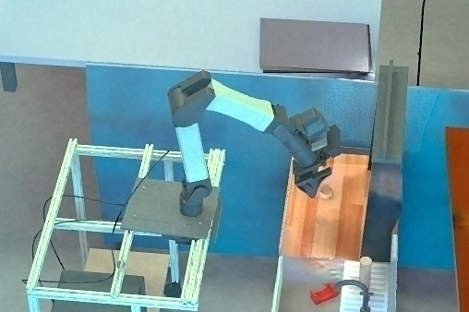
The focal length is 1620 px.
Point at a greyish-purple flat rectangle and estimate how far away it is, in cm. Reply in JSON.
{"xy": [320, 41], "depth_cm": 450.9}
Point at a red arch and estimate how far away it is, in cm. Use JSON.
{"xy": [326, 295], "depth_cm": 414.1}
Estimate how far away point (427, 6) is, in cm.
577.7
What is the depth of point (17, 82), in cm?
546.8
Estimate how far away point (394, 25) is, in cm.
570.0
